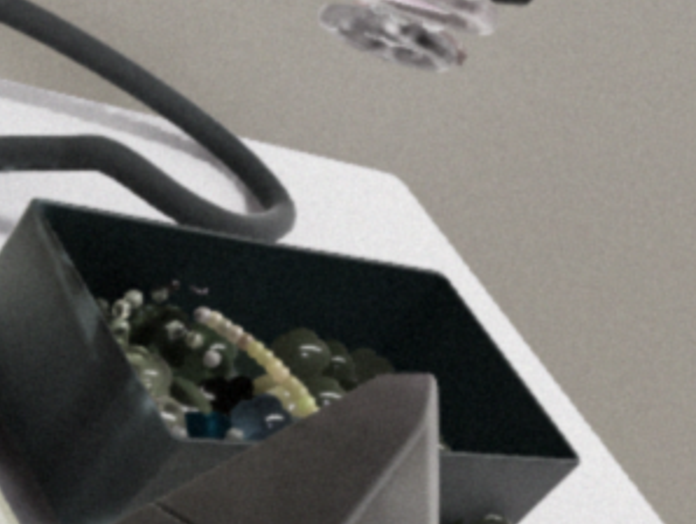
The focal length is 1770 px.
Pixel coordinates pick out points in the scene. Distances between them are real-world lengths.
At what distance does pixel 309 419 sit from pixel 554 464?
1.096 ft

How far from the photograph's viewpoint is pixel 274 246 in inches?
17.06

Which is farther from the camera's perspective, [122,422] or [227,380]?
[227,380]

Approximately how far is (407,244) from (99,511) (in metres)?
0.244

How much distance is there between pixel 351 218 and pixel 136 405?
0.230 metres

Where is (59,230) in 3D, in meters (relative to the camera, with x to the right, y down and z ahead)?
(-0.063, -0.007, 0.391)

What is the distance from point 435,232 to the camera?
605mm

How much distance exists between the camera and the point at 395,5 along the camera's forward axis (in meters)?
0.170

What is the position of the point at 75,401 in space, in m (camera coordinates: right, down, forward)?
(-0.055, 0.028, 0.364)

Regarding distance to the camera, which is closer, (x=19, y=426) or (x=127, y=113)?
(x=19, y=426)

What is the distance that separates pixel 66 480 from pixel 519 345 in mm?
240

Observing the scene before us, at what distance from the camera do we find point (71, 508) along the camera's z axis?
1.189 ft

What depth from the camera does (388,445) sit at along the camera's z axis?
100 mm

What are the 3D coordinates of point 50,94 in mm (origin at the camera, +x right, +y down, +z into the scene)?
(-85, -48, 512)

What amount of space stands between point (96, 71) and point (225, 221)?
0.236ft

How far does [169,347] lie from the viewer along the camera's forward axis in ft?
1.355

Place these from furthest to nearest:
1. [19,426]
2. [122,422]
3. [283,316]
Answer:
[283,316] > [19,426] > [122,422]

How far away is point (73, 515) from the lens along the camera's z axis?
36.2cm

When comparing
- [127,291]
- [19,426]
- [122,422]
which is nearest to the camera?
[122,422]

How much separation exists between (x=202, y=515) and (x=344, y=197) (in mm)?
497

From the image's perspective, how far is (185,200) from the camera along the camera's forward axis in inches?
17.55

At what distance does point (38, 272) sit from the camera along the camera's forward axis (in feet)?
1.233
